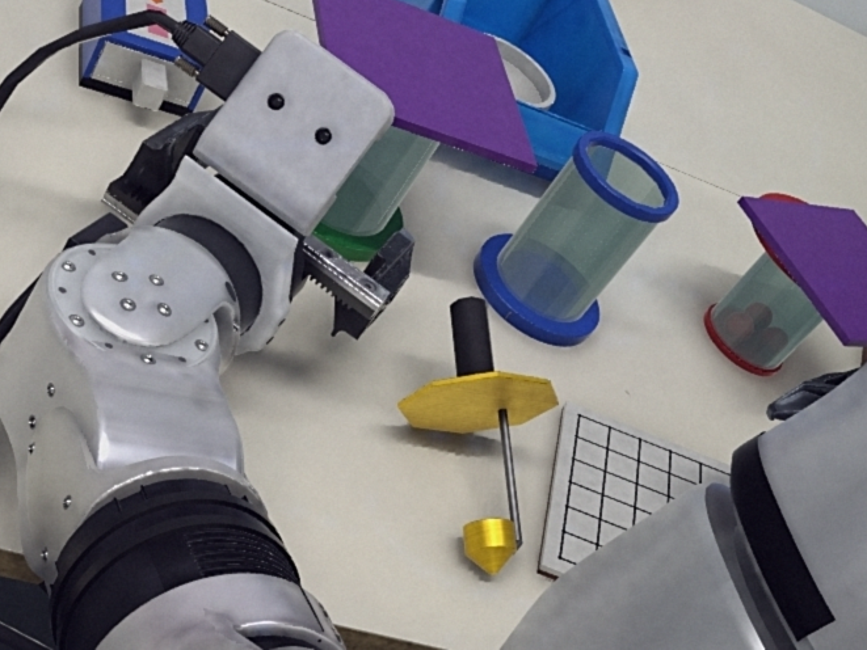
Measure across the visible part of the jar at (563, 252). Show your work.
True size ~ 10.5 cm
Endpoints: (510, 324), (641, 150)
Size in the image = sqrt((641 - 510)**2 + (324 - 150)**2) = 218 px
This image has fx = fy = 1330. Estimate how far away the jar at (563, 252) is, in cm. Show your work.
Depth = focal length * true size / size in the image = 1330 * 10.5 / 218 = 64.1 cm
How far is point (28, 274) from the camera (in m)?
0.51
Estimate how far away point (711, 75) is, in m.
1.00
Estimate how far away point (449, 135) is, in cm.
55.2
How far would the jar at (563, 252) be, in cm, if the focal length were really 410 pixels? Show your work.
Depth = focal length * true size / size in the image = 410 * 10.5 / 218 = 19.7 cm
